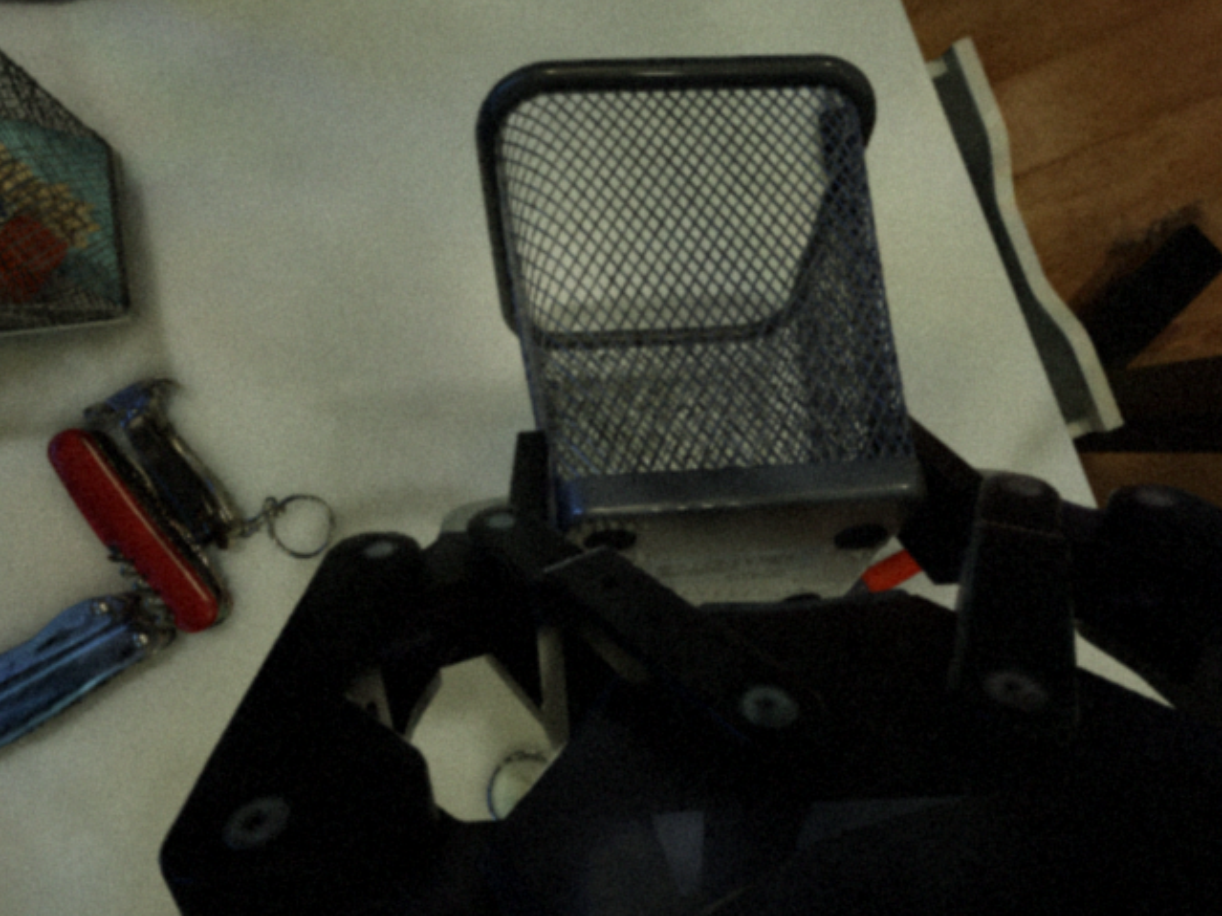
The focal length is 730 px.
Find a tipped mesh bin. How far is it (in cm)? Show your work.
Location: (800, 534)
Edges: (520, 351), (887, 303)
Size in pixels = sqrt((887 - 520)^2 + (351 - 303)^2) = 370 px
True size: about 7.7 cm
Depth = focal length * true size / size in pixels = 730 * 7.7 / 370 = 15.2 cm
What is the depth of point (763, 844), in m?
0.06
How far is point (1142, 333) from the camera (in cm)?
92.1
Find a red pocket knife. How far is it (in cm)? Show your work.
Location: (102, 475)
Edges: (64, 430), (210, 628)
Size in pixels = sqrt((210 - 64)^2 + (628 - 430)^2) = 246 px
True size: about 9.1 cm
Depth = focal length * true size / size in pixels = 730 * 9.1 / 246 = 27.0 cm
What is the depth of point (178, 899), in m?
0.07
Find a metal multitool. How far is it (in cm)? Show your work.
Location: (71, 649)
Edges: (18, 644), (60, 715)
Size in pixels = sqrt((60 - 18)^2 + (715 - 644)^2) = 82 px
True size: about 3.1 cm
Depth = focal length * true size / size in pixels = 730 * 3.1 / 82 = 27.6 cm
